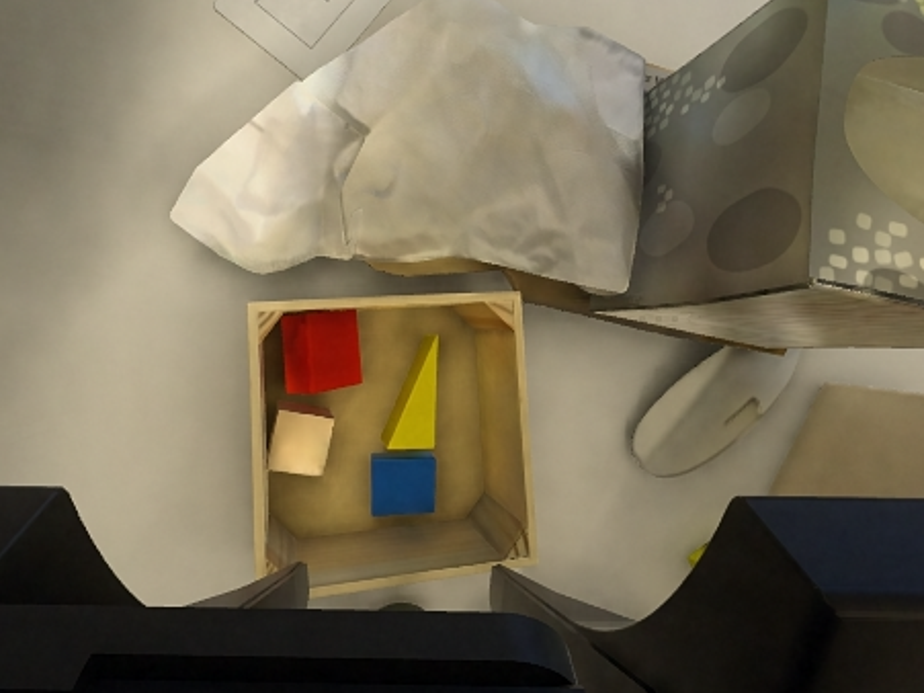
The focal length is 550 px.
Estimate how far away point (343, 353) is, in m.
0.281
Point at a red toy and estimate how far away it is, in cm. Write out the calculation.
Pixel: (316, 335)
Opposite edges: (318, 311), (324, 391)
Apparent size = sqrt((324 - 318)^2 + (391 - 311)^2) = 80 px
Physical size: about 3.9 cm
Distance from the camera = focal length * physical size / apparent size = 550 * 3.9 / 80 = 26.8 cm
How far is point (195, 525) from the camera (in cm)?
28.8
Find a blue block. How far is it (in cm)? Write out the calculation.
Pixel: (414, 488)
Opposite edges: (371, 483), (436, 483)
Apparent size = 436 - 371 = 65 px
Physical size: about 3.5 cm
Distance from the camera = focal length * physical size / apparent size = 550 * 3.5 / 65 = 29.6 cm
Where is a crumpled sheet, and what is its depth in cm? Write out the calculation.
Pixel: (447, 130)
Opposite edges: (252, 120), (643, 144)
Apparent size = sqrt((643 - 252)^2 + (144 - 120)^2) = 392 px
Physical size: about 19.1 cm
Distance from the camera = focal length * physical size / apparent size = 550 * 19.1 / 392 = 26.8 cm
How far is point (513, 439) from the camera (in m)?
0.276
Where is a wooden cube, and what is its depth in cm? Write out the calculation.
Pixel: (304, 445)
Opposite edges: (293, 473), (307, 404)
Apparent size = sqrt((307 - 293)^2 + (473 - 404)^2) = 70 px
Physical size: about 3.5 cm
Distance from the camera = focal length * physical size / apparent size = 550 * 3.5 / 70 = 27.5 cm
